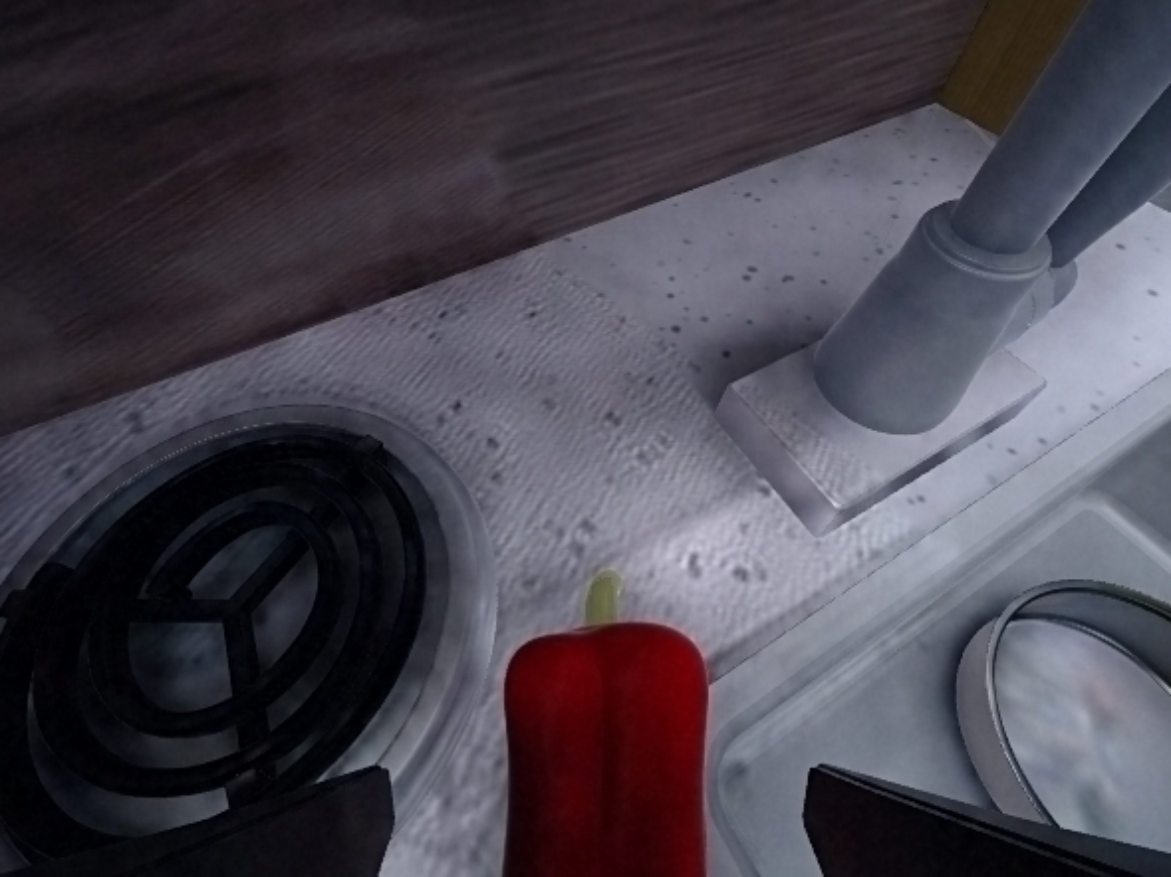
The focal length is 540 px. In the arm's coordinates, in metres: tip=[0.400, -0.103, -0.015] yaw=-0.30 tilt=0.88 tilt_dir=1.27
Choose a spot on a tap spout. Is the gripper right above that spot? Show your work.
Tap spout: at (1104, 90)
Where the gripper would land: (597, 789)
Offset right in the picture ≈ 0.089 m
Offset up in the picture ≈ 0.100 m
Picture right, in the arm's axes = (cos(yaw), sin(yaw)) = (cos(-0.30), sin(-0.30)) = (0.955, -0.296)
Picture up, in the arm's axes = (-sin(yaw), cos(yaw)) = (0.296, 0.955)
Move = offset right × picture right + offset up × picture up = 0.089 × (0.955, -0.296) + 0.100 × (0.296, 0.955) = (0.115, 0.069) m
New position = tip + move = (0.400, -0.103) + (0.115, 0.069) = (0.515, -0.034) m
Distance to move = √(0.115² + 0.069²) = 0.134 m
Lined up (within 0.02 m)? 0.134 ≥ 0.02, so no
